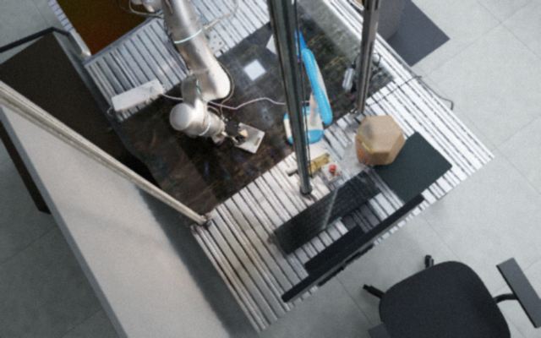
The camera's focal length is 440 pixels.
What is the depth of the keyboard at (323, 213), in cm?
180.8
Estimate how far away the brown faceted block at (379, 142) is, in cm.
179.6
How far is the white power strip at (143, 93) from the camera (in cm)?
203.7
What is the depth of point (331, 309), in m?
2.428
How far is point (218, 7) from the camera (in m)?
2.178
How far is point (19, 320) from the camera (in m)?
2.604
